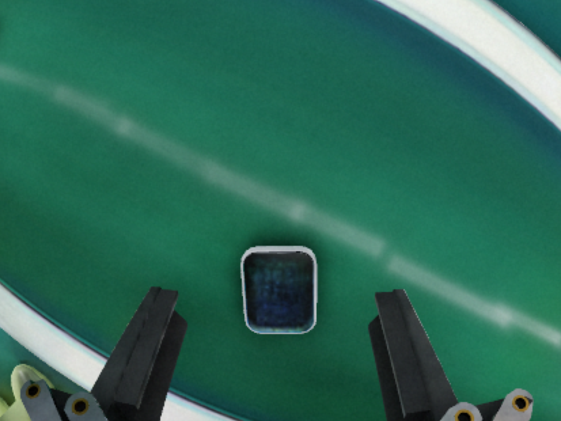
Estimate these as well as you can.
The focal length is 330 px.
The z-distance from the camera to the spot at (351, 333) is 177 millimeters.
The distance of the spot at (12, 300) from the spot at (46, 319) is about 35 millimeters.
Straight-line distance, the spot at (72, 375) to the spot at (351, 333): 201 millimeters.
